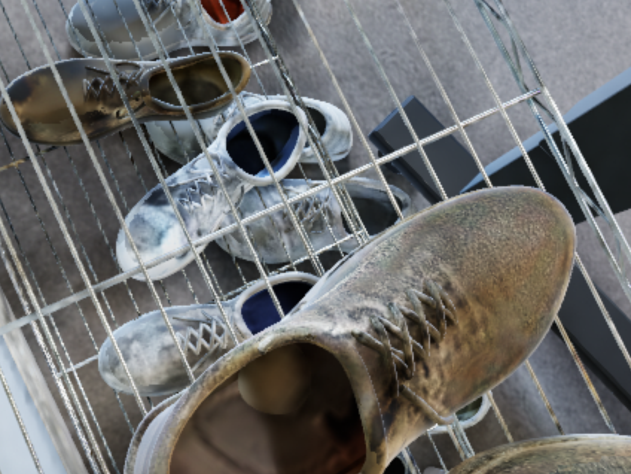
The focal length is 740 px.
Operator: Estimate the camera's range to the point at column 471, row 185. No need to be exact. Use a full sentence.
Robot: The distance between the lens and the point at column 471, row 185 is 92 cm.
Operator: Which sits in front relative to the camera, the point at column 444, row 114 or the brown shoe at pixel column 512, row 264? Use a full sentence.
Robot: Of the point at column 444, row 114 and the brown shoe at pixel column 512, row 264, the lower depth value goes to the brown shoe at pixel column 512, row 264.
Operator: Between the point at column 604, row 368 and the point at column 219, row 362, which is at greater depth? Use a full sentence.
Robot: Comparing the point at column 604, row 368 with the point at column 219, row 362, the object at greater depth is the point at column 604, row 368.
